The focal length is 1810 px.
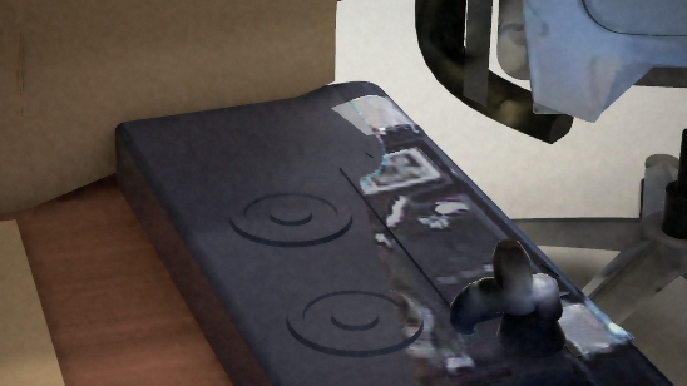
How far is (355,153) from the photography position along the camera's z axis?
3.513 feet

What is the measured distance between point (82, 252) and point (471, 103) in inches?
42.76

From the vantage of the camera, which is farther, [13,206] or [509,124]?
[509,124]

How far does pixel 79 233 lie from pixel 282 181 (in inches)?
5.32

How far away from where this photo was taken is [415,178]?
3.395 ft

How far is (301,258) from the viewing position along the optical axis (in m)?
0.952

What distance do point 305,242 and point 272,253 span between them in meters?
0.019

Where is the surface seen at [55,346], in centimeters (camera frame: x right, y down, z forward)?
(-15.4, 8.2, 96.7)

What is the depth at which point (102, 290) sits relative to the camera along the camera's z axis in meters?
1.022

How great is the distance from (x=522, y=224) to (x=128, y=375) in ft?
4.102

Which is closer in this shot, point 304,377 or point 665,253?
point 304,377

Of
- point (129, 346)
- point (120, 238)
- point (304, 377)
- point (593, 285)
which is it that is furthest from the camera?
point (593, 285)

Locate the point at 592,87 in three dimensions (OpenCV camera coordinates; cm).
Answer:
(23.7, -10.1, 172.7)

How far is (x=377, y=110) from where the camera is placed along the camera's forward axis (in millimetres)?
1122

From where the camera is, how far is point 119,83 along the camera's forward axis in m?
1.096

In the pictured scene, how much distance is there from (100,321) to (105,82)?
0.171 metres

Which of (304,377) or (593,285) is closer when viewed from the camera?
(304,377)

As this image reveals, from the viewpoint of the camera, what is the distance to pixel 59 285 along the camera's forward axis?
1.026 m

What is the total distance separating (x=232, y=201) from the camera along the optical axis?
1012 mm

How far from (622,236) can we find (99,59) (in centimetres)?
110.8

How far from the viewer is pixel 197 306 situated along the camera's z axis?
0.968 meters

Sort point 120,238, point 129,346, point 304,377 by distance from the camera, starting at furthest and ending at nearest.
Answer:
point 120,238, point 129,346, point 304,377

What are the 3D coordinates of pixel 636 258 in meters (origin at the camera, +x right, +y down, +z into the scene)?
(0.326, 0.073, 2.020)
